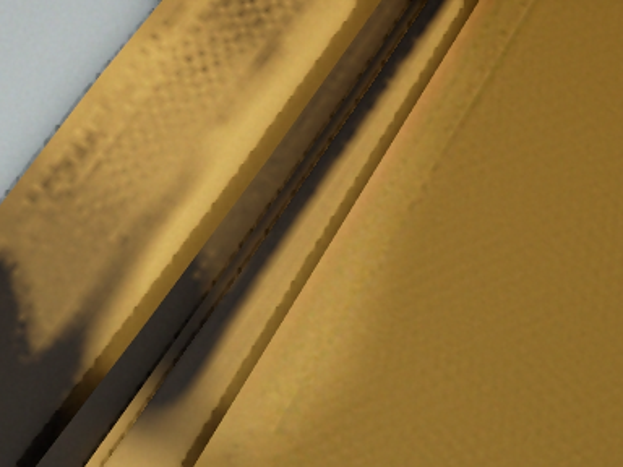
how about the spot at (322, 234), is it farther than 1000 millimetres from the camera
(yes/no)
Answer:
no
Is the spot at (403, 333) more than 800 millimetres from where the picture was taken? (yes/no)
Answer:
no
Checking: how far is the spot at (424, 458) from my camera right now, in mm? Digits only.
Answer:
558
Length of the straight line joining the spot at (485, 333) and the spot at (176, 461), in mm? Digits only.
Answer:
70
How far from the camera would you say the spot at (10, 206) is, in mm? Digits only.
Answer:
611
What's the distance to the spot at (485, 333) from the camera position, in mm? Digits only.
Answer:
572
From this vantage point, how far off is the spot at (541, 55), in mm? Digits only.
Answer:
603
